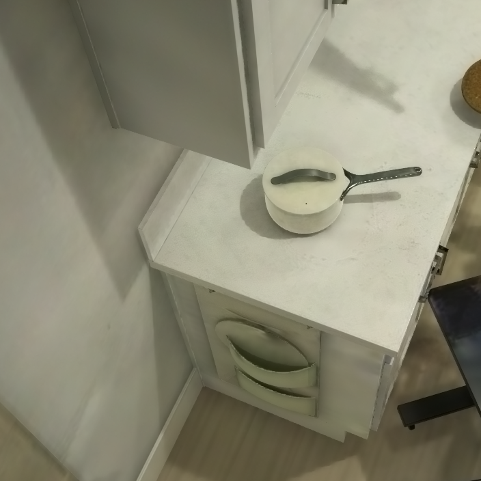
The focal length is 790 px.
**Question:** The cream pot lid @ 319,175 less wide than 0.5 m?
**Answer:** yep

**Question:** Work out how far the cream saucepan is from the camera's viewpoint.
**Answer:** 1.91 m

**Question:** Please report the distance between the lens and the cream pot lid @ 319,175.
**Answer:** 1.91 m

